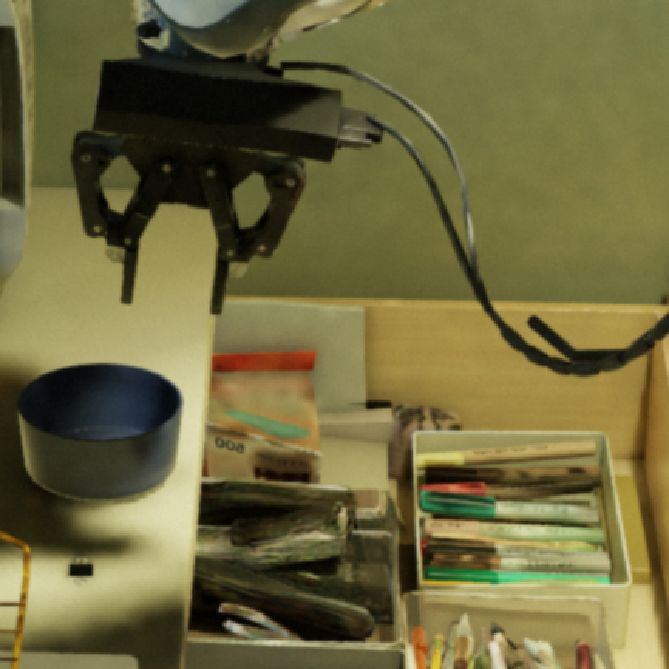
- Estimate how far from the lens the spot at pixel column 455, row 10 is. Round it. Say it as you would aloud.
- Two hundred thirty-seven centimetres.
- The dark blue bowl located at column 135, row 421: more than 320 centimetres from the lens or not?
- Nope.
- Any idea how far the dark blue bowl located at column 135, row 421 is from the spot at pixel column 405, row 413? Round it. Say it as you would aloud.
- Forty centimetres.
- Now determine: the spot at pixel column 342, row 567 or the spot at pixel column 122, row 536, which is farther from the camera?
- The spot at pixel column 342, row 567.
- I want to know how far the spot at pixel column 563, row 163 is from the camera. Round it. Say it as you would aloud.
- Two hundred forty-three centimetres.
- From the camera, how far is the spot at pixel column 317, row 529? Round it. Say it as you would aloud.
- Two hundred twenty-four centimetres.
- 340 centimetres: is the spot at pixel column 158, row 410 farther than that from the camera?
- Nope.
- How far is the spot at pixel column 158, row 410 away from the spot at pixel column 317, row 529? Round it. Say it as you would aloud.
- Twenty-two centimetres.
